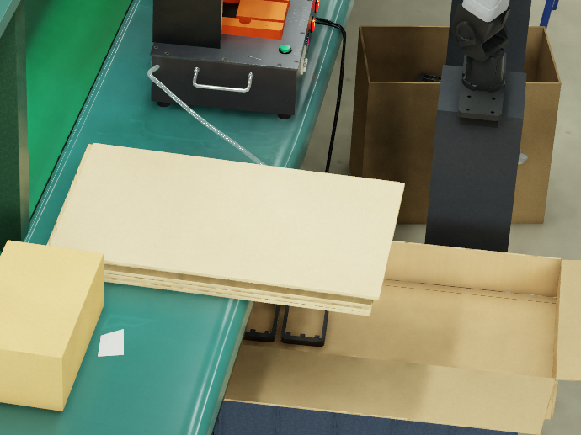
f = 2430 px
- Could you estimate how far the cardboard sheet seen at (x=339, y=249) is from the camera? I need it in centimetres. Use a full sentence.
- The distance from the camera to the cardboard sheet seen at (x=339, y=249) is 355 cm.
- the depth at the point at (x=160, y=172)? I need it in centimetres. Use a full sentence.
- The distance between the camera and the point at (x=160, y=172) comes out to 368 cm.
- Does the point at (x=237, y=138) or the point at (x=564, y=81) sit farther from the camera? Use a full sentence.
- Of the pair the point at (x=237, y=138) and the point at (x=564, y=81), the one farther out is the point at (x=564, y=81).
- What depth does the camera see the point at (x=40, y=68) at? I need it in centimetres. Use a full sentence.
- The z-distance from the camera to the point at (x=40, y=68) is 400 cm.
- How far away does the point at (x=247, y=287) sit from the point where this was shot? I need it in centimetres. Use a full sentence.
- Relative to the camera, the point at (x=247, y=287) sits at a depth of 349 cm.
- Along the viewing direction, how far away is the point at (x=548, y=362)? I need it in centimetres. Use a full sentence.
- The distance between the camera and the point at (x=548, y=362) comes out to 384 cm.
